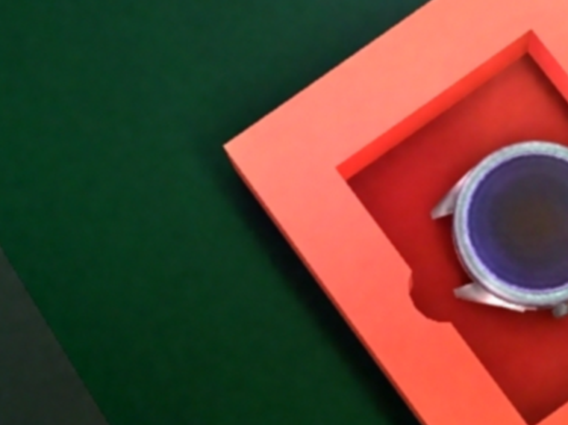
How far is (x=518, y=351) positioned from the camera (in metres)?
0.482

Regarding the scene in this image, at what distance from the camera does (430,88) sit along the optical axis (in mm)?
480

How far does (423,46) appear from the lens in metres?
0.483

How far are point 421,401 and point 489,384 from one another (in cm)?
1.7

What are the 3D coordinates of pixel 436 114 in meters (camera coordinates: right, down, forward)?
(0.039, -0.025, 0.496)

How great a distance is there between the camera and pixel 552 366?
48.1 centimetres

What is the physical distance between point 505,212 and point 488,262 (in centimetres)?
1.3

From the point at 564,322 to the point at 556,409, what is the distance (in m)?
0.022

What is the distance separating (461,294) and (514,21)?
69 mm

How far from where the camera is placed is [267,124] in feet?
1.581

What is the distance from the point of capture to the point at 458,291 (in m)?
0.483

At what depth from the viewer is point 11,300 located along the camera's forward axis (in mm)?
1268

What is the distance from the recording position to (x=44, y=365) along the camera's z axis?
1257 mm

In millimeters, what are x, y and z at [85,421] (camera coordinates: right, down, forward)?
(-127, 134, 1246)

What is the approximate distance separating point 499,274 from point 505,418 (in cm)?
3.7

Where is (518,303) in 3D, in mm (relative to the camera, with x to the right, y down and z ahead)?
(58, 22, 476)

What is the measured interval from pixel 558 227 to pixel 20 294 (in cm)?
82.8

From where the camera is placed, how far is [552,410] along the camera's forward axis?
0.478m
